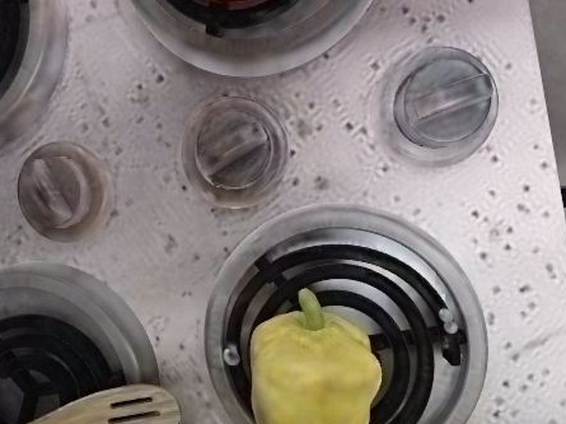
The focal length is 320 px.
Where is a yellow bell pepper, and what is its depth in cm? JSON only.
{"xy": [321, 372], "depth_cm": 9.9}
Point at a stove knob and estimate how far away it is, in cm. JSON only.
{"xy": [220, 143], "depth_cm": 14.1}
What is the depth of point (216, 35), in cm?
14.4
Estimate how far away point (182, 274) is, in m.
0.171
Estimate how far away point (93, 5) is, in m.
0.166
